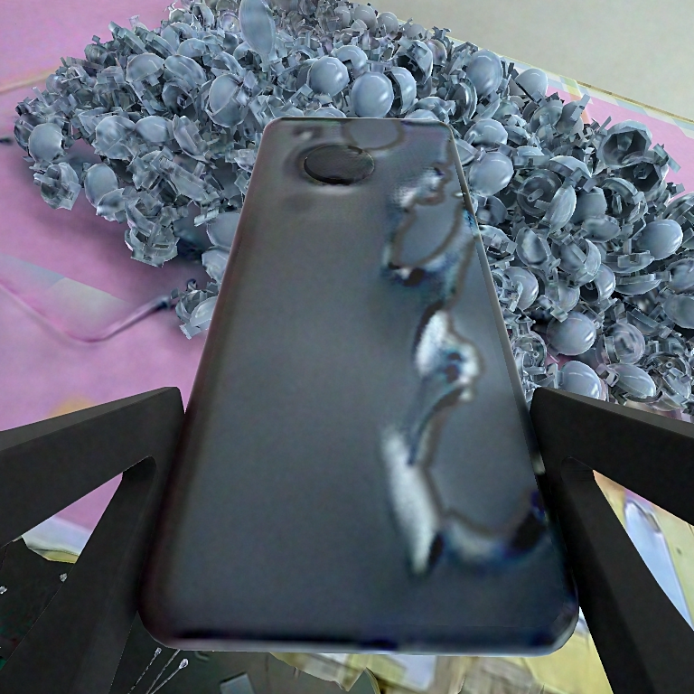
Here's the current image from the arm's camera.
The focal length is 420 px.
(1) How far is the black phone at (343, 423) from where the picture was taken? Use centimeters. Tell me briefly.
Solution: Depth: 8.2 cm.
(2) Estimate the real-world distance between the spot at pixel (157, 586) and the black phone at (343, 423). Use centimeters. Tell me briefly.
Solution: About 4.0 cm.
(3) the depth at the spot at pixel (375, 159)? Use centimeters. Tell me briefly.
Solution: It's 14.0 cm away.
